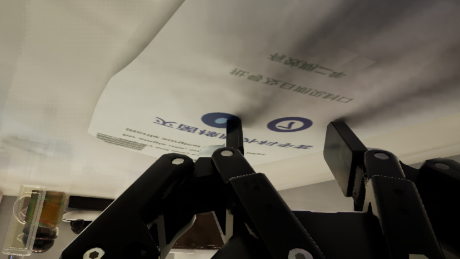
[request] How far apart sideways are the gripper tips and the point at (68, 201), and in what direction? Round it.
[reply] 11 in left
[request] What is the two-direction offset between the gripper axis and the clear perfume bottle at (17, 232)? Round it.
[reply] 11 in left, then 8 in down
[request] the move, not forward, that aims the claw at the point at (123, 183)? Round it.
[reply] 6 in left, then 6 in down
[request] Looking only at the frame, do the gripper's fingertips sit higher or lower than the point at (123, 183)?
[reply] higher
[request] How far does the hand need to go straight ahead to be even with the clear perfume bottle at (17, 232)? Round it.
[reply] approx. 6 in
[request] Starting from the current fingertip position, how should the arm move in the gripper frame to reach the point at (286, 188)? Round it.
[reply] 2 in right, then 6 in down, then 7 in forward
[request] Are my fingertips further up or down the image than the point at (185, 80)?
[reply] down
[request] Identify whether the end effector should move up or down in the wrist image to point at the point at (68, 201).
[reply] down
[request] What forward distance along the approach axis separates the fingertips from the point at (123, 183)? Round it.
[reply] approx. 7 in
